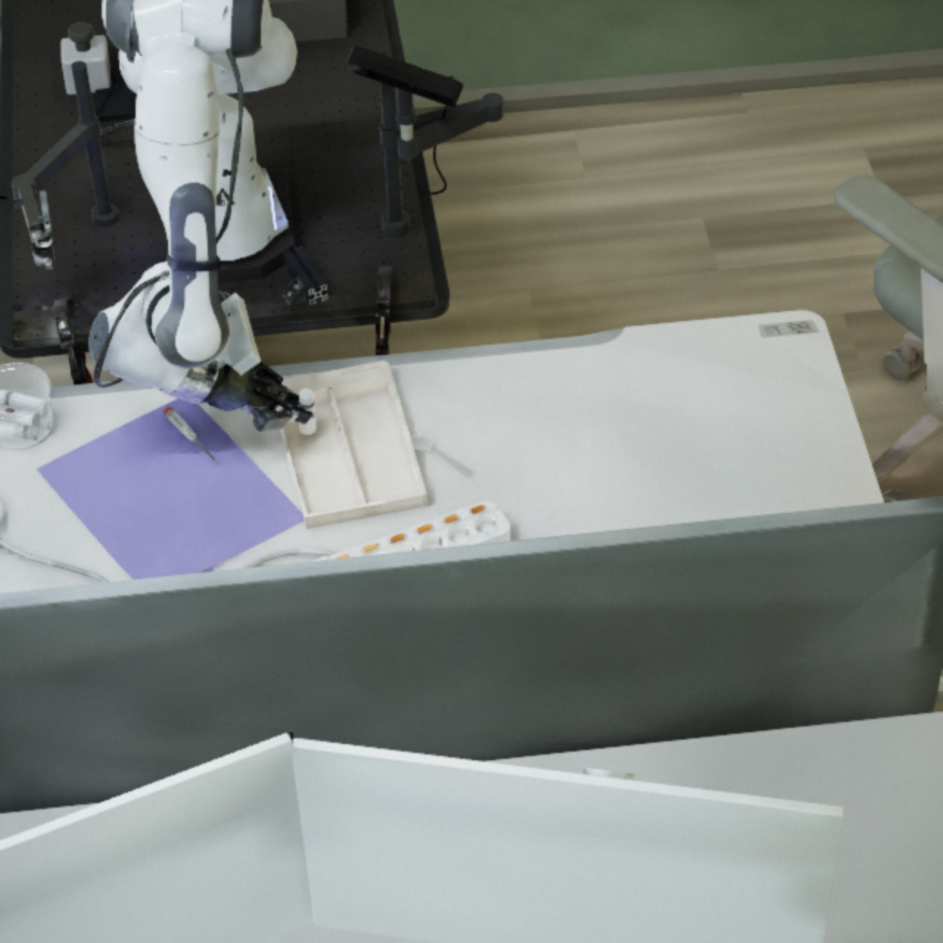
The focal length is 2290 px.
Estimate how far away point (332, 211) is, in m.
3.67
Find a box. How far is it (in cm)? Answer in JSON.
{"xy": [363, 425], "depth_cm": 338.0}
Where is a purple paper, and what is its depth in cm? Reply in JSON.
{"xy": [177, 495], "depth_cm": 329.3}
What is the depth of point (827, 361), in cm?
345.5
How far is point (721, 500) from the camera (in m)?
3.27
